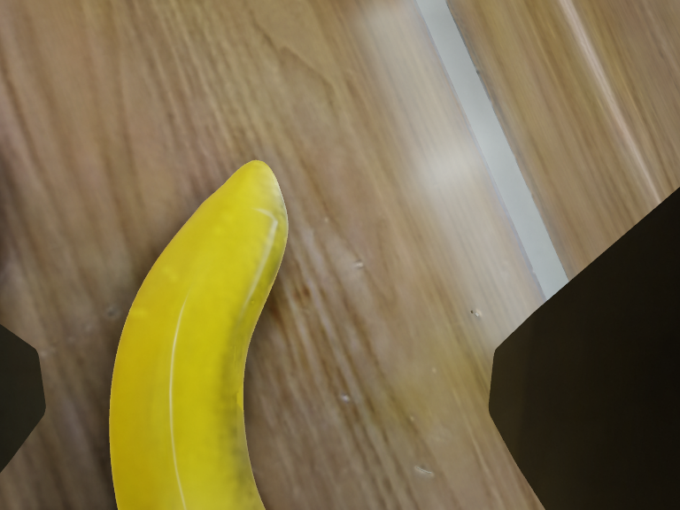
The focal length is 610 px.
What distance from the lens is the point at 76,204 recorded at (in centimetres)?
20.0

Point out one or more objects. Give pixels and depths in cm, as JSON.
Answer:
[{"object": "toy banana", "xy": [197, 444], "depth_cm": 16.7}]

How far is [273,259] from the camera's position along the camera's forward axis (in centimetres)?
19.4

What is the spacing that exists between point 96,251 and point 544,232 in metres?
0.205

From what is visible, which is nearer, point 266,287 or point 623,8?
point 266,287

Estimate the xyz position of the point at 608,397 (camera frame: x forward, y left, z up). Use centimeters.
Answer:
(6.6, -2.8, -1.5)

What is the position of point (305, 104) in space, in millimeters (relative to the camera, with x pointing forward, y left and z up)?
(253, 14, 62)

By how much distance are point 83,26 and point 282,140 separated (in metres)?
0.084

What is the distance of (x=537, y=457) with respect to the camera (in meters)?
0.084

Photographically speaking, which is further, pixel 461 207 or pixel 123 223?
pixel 461 207

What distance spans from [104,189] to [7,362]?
13.0cm

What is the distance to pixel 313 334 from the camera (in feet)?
0.752

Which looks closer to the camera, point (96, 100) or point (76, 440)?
point (76, 440)

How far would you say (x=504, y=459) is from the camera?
0.255 m

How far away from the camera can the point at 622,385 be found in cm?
6.4

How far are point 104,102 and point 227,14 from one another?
0.219 feet

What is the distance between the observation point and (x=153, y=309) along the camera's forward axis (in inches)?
6.94

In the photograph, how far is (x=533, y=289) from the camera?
0.938 ft
